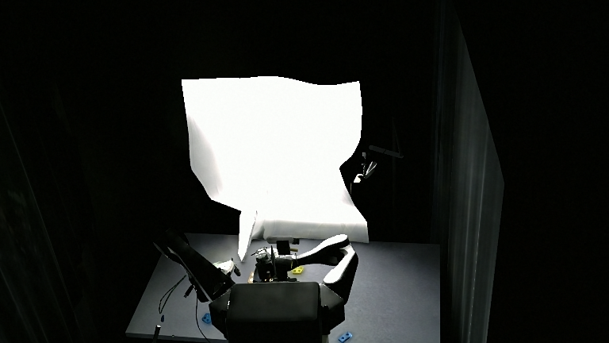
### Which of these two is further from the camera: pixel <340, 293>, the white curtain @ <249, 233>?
white curtain @ <249, 233>

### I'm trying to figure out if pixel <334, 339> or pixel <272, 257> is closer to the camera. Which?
pixel <272, 257>

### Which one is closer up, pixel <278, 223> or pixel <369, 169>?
pixel <369, 169>

